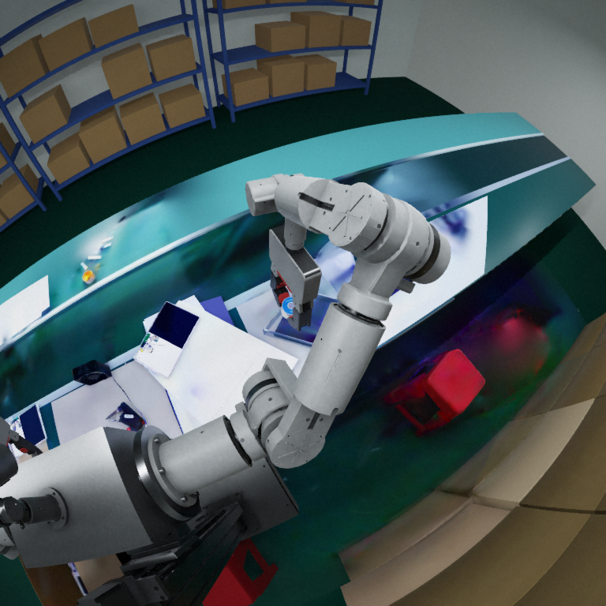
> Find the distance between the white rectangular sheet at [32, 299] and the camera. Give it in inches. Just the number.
40.5
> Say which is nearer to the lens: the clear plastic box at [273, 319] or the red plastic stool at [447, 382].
clear plastic box
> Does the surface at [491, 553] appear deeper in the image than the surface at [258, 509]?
Nope
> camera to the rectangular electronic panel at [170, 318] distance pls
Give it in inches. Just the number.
39.0
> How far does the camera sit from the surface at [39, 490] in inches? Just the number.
10.5
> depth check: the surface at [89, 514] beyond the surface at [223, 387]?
Nope
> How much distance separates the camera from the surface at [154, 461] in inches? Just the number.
13.5
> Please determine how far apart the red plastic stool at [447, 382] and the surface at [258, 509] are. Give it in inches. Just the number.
39.5
